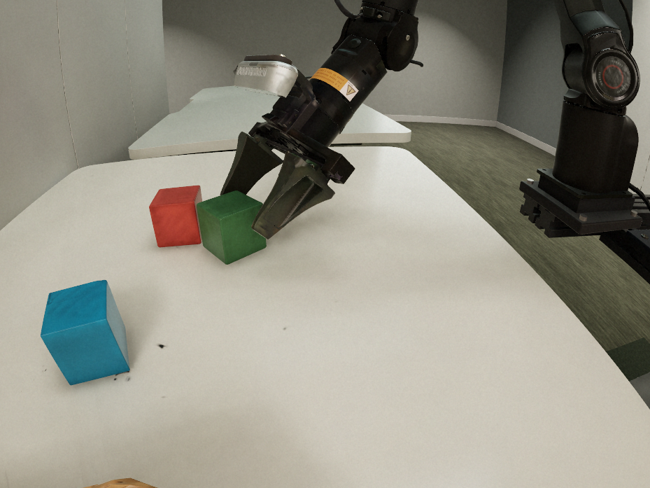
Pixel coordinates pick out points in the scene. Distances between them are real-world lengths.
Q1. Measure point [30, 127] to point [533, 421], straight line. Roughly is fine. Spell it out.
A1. Thirty-two inches.

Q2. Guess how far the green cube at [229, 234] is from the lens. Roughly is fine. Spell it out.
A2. Thirteen inches.

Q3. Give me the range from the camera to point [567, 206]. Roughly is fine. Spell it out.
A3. Twelve inches.

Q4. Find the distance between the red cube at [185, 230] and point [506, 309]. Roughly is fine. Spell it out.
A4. Thirteen inches.

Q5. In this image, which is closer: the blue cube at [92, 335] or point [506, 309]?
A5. The blue cube at [92, 335].

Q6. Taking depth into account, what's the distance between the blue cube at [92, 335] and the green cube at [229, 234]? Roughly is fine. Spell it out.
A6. Six inches.

